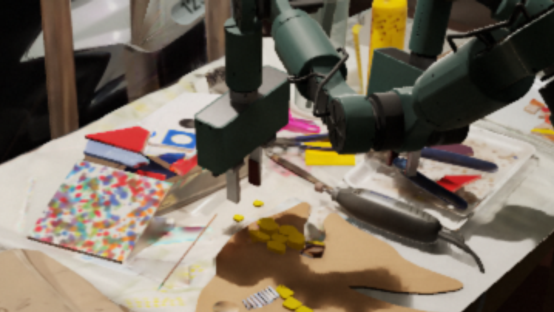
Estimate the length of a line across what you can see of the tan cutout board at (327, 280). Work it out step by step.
Physical size ~ 31.3 cm
Opposite edges: (205, 285), (450, 276)
Size in the image = sqrt((450 - 205)**2 + (285 - 276)**2) = 245 px
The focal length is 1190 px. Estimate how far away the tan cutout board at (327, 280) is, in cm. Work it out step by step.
Depth = focal length * physical size / size in the image = 1190 * 31.3 / 245 = 152.0 cm
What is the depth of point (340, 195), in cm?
164.3
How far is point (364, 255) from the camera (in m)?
1.56
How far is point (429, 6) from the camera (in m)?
1.56
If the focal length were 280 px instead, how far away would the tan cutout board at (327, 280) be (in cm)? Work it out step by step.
Depth = focal length * physical size / size in the image = 280 * 31.3 / 245 = 35.8 cm
